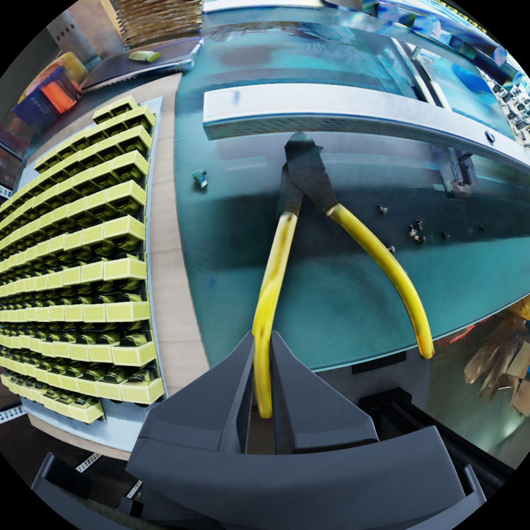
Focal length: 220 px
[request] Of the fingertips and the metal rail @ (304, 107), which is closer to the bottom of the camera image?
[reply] The fingertips are closer to the bottom edge than the metal rail @ (304, 107).
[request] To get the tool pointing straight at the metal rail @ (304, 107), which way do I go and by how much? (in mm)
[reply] Jog 19 mm to the right and 116 mm up.
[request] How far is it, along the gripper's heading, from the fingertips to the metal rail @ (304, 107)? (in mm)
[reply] Roughly 17 mm ahead of the tips.
